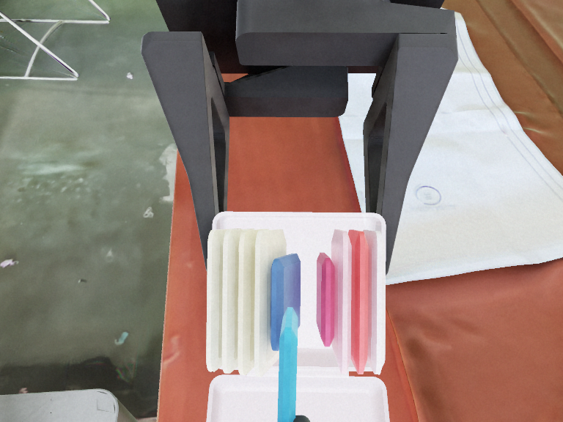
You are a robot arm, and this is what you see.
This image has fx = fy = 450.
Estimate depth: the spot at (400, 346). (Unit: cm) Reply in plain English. From the viewpoint of this photo, the spot at (400, 346) is 34.0 centimetres away.
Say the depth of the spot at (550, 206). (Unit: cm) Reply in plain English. Seen from the camera, the spot at (550, 206) lies at a depth of 43.1 centimetres.
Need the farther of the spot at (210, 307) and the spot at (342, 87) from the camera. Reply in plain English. From the camera's viewpoint, the farther of the spot at (210, 307) and the spot at (342, 87) is the spot at (342, 87).
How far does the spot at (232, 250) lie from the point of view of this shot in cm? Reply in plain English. In camera coordinates, the spot at (232, 250) has a depth of 13.2 centimetres.
